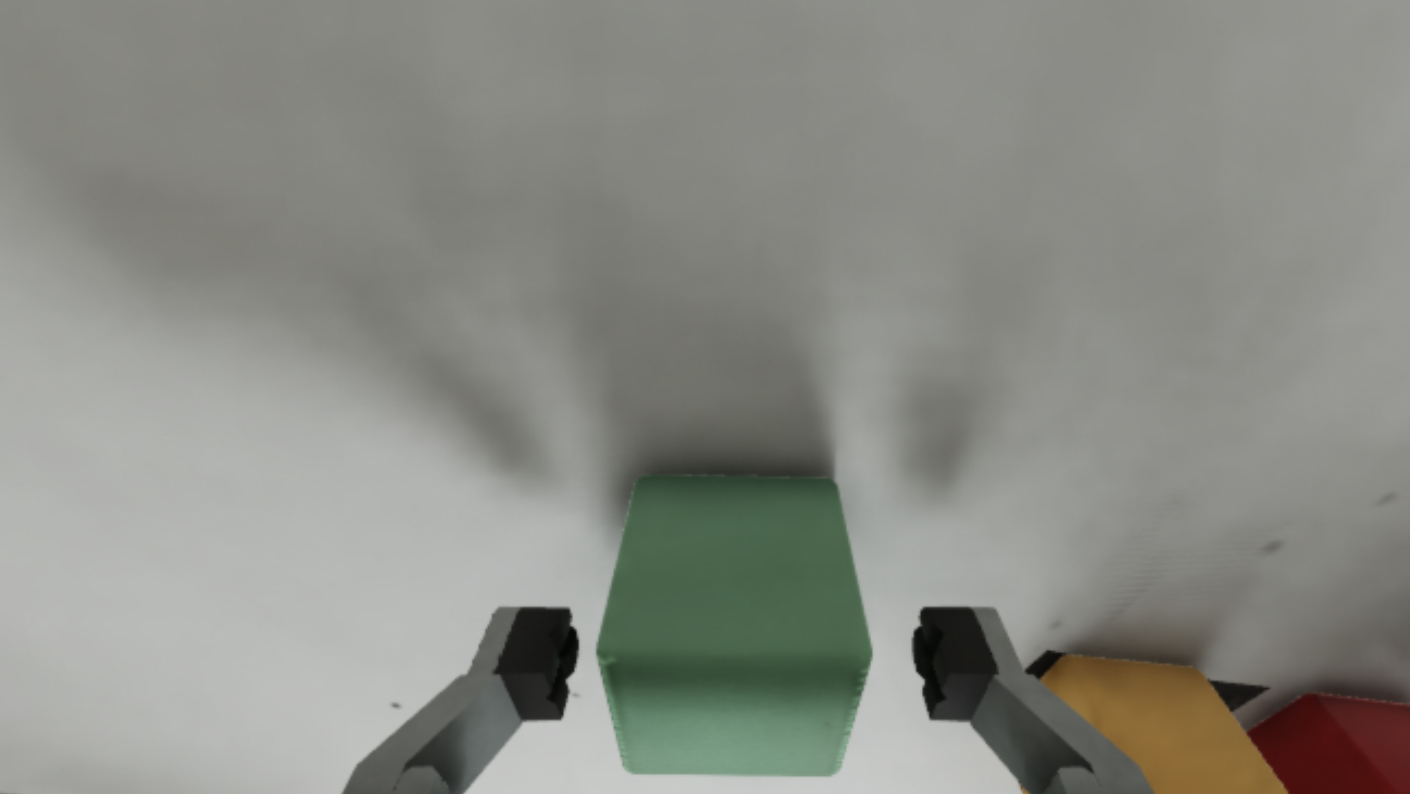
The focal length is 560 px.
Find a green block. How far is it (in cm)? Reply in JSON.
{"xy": [701, 638], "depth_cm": 9.5}
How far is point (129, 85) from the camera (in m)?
0.08
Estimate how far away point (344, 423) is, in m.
0.12
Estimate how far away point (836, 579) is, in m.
0.11
